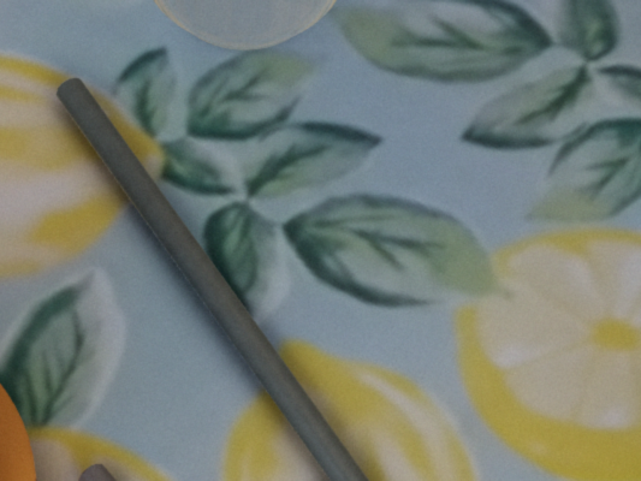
Depth estimate for the straw at column 107, row 143, please.
~0.667 m
how far is it the spot at column 345, row 321 to the straw at column 107, row 143
~0.079 m
Checking: how far is the spot at column 463, row 390 from my camera right now?
~0.645 m
